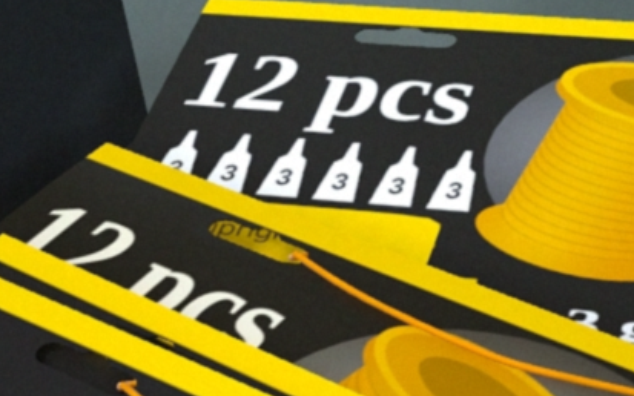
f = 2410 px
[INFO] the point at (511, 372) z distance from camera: 49.7 cm
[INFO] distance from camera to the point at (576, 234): 54.8 cm
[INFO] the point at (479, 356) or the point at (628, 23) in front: the point at (479, 356)
